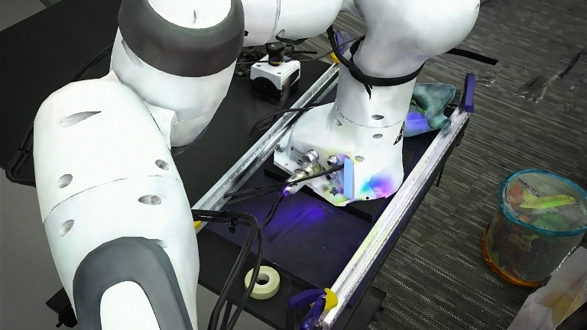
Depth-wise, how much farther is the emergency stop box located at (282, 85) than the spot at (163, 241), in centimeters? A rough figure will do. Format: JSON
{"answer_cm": 68}
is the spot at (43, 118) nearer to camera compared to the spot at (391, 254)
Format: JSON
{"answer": true}
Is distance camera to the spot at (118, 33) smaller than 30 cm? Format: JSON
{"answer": false}
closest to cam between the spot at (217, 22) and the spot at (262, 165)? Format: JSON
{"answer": "spot at (217, 22)"}
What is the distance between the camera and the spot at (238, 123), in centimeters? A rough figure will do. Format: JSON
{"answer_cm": 103}
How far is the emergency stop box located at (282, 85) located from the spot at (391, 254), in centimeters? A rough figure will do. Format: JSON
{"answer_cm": 106}
